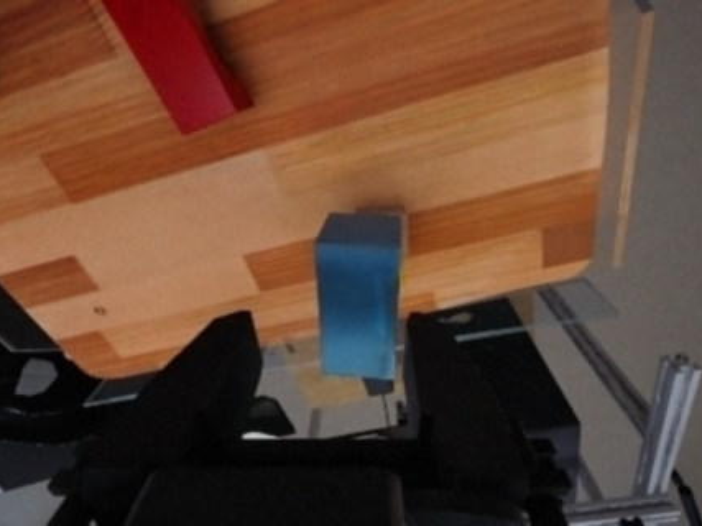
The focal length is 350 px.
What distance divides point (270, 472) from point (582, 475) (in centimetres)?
76.2

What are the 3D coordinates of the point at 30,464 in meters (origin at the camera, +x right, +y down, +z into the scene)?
(-0.406, 0.256, 0.465)

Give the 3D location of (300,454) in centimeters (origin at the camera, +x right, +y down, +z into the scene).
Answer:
(-1.0, 3.9, 7.3)

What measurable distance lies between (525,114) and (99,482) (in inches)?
8.52

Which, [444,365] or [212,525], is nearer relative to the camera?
[212,525]

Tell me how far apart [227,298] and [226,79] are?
145 millimetres

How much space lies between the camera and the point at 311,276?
241mm

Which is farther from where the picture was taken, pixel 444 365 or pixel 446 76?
pixel 446 76

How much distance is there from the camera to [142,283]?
25.0 centimetres

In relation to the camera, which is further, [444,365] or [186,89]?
[186,89]

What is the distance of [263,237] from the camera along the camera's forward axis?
8.96 inches

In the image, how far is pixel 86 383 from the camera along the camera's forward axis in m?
0.41

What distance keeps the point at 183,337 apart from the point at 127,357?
54mm

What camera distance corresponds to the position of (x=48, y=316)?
10.59 inches

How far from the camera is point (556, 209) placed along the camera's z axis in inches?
8.22

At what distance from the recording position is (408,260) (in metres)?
0.23

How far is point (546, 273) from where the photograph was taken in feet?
0.76
